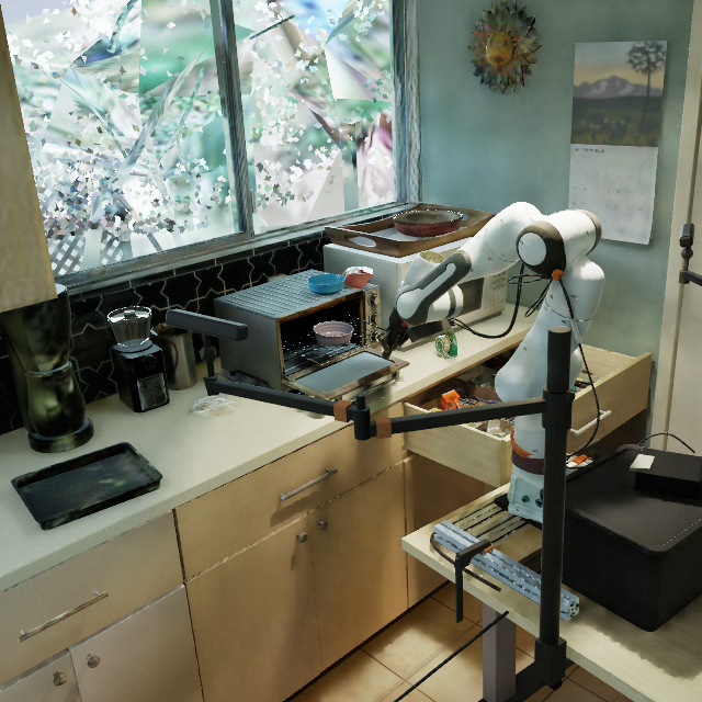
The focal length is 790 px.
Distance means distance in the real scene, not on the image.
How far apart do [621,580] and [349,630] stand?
109.8cm

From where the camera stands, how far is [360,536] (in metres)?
2.369

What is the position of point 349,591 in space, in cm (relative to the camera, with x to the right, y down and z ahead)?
(-0.5, 73.1, 239.3)

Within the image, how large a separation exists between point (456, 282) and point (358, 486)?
0.771 metres

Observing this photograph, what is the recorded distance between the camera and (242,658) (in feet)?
6.998

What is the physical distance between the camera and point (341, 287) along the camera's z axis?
2.381 meters

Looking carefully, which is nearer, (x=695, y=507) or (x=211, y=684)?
(x=695, y=507)

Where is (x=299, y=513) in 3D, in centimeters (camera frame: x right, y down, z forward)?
(-14.0, 44.6, 216.0)

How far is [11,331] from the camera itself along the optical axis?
6.398 feet

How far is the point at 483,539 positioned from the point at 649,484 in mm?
391

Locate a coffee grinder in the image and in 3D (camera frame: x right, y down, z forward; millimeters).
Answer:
(150, 392), at (-573, 118, 2256)

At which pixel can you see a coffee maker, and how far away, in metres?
(64, 422), 2.049 metres

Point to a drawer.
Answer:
(336,459)

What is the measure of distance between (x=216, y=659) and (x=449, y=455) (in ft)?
2.792

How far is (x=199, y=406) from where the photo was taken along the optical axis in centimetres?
226.8

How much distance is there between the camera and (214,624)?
2.031 metres

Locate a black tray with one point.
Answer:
[61,482]

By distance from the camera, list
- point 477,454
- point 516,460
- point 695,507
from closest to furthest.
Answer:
1. point 695,507
2. point 516,460
3. point 477,454

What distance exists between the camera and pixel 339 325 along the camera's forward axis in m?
2.349

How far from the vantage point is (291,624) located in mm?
2239

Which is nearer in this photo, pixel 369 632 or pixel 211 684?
pixel 211 684

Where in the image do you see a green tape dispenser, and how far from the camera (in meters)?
(444, 346), 2.503 meters
